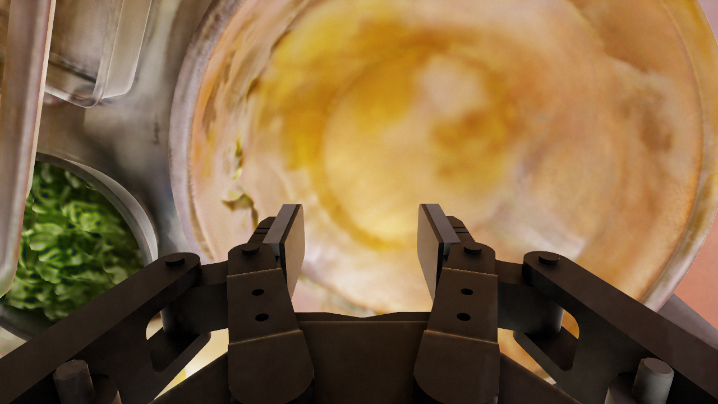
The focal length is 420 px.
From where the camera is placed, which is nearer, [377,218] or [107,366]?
[107,366]

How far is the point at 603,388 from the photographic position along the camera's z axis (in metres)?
0.086

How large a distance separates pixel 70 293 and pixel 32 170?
0.303m

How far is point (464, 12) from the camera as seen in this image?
37.1 cm

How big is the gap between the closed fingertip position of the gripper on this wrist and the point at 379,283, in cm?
31.2

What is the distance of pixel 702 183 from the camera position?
28.6 centimetres

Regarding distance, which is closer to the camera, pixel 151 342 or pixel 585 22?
pixel 151 342

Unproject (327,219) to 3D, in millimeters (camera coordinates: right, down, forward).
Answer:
(-34, 19, 456)

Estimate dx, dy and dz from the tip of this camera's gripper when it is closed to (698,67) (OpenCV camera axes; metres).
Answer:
(0.214, -0.097, 0.108)

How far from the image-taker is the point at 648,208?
0.335 m

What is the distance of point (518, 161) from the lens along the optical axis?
426 mm

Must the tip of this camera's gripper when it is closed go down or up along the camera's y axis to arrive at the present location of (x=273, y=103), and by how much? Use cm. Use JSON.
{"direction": "up", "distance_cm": 10.5}

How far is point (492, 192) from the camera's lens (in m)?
0.439

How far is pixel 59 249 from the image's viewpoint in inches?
17.35

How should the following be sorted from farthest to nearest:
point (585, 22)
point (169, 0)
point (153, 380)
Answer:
point (169, 0), point (585, 22), point (153, 380)

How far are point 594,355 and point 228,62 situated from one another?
30.8cm

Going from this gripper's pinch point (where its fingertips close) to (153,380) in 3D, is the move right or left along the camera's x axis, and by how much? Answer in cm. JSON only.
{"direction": "left", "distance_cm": 4.8}

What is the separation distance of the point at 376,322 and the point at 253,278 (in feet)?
0.092

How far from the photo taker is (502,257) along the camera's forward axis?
440 mm

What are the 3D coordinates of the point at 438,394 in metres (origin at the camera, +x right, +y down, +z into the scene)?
(0.011, 0.026, 0.056)

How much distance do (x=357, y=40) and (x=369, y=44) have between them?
0.044 ft

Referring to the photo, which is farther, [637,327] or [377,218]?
[377,218]

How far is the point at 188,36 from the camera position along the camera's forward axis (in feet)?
1.377

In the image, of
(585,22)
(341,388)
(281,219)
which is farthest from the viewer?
(585,22)

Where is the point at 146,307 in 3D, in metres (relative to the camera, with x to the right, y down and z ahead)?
(-0.046, 0.023, 0.091)

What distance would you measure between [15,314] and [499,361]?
58.7cm

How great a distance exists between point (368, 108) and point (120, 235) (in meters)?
0.292
